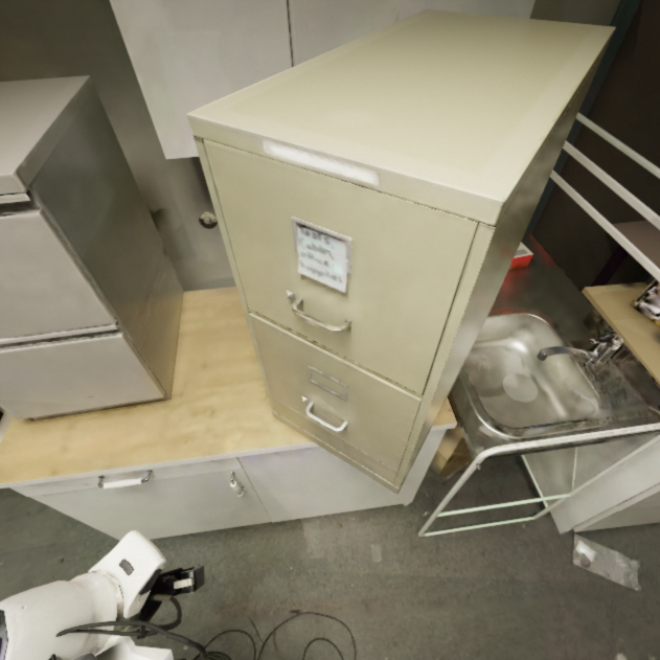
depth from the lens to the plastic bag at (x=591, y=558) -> 1.56m
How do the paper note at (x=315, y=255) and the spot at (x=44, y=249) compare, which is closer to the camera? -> The paper note at (x=315, y=255)
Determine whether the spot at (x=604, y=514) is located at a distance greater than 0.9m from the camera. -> Yes
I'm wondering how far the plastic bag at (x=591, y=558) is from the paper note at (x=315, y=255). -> 1.87m
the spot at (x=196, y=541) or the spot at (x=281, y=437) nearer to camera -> The spot at (x=281, y=437)
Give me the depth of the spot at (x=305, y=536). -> 1.64m
